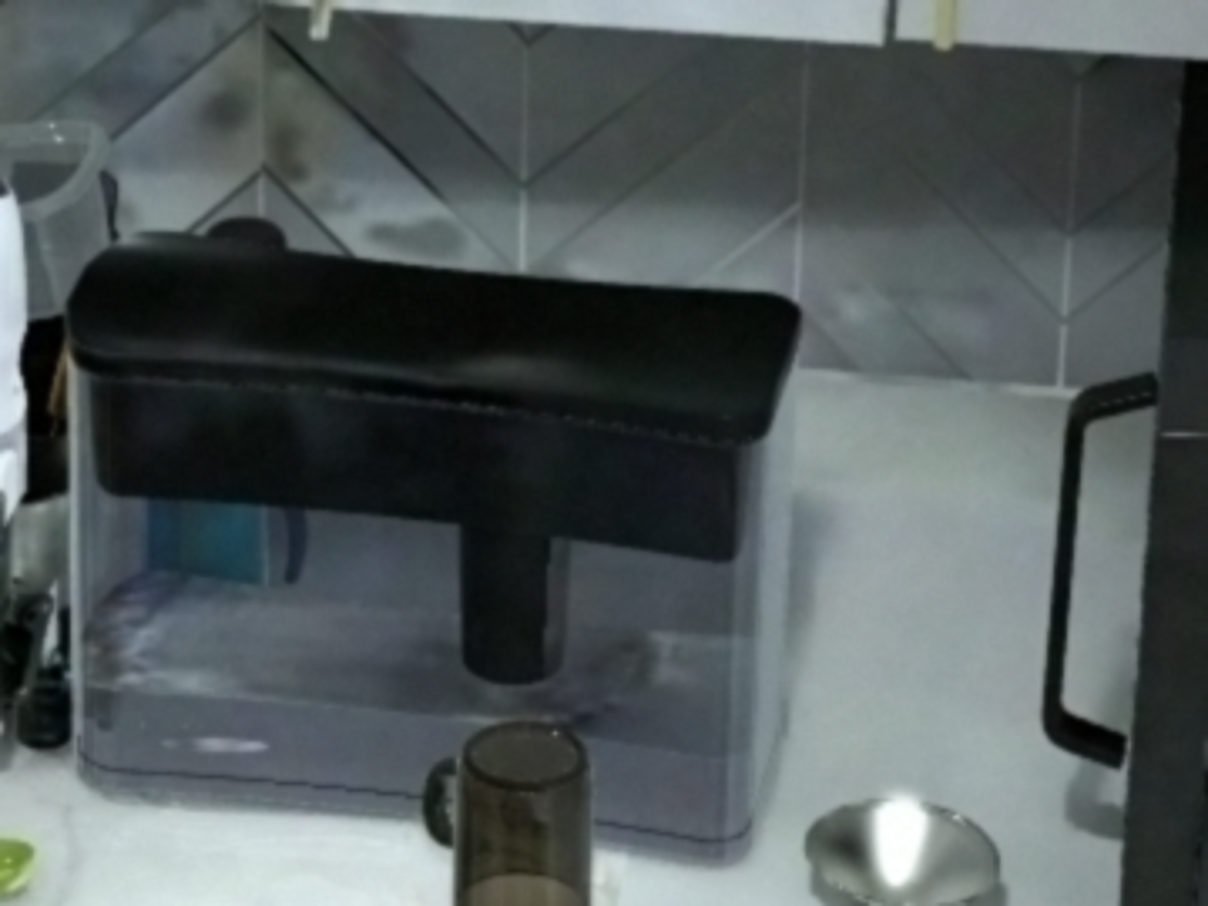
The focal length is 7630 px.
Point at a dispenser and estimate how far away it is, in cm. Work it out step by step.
Pixel: (156, 280)
Edges: (67, 297), (787, 371)
Apparent span = sqrt((787 - 67)^2 + (371 - 297)^2) = 724 px
Physical span: about 35.6 cm
Depth = focal length * physical span / apparent span = 7630 * 35.6 / 724 = 375.2 cm
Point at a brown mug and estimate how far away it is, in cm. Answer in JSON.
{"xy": [498, 890], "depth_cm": 371.2}
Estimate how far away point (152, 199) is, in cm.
423.3
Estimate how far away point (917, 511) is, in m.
4.08
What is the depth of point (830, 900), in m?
3.76
